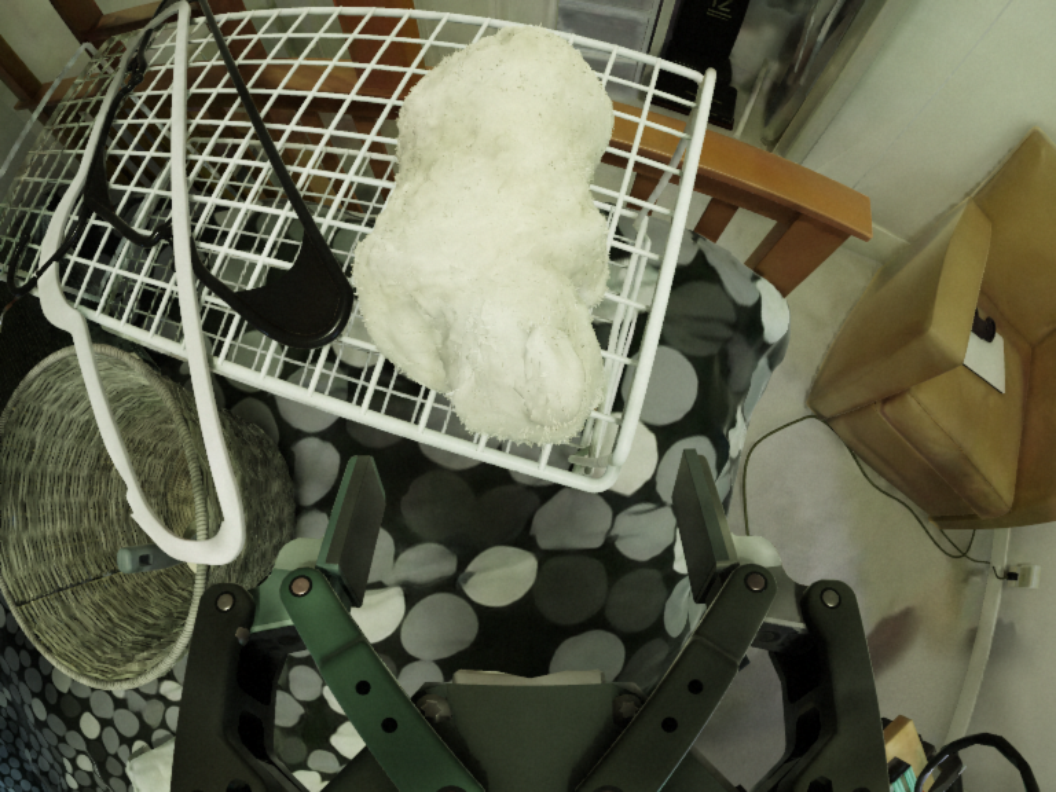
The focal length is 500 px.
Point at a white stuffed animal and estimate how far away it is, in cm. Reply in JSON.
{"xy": [510, 249], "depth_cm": 14.8}
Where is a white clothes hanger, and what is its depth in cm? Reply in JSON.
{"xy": [195, 348], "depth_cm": 20.3}
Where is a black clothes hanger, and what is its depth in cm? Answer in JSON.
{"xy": [282, 312], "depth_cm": 21.0}
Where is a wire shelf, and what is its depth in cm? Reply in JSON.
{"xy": [443, 442], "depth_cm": 21.1}
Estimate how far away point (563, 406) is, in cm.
13.4
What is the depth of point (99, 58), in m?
0.270
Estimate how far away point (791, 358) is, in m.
1.425
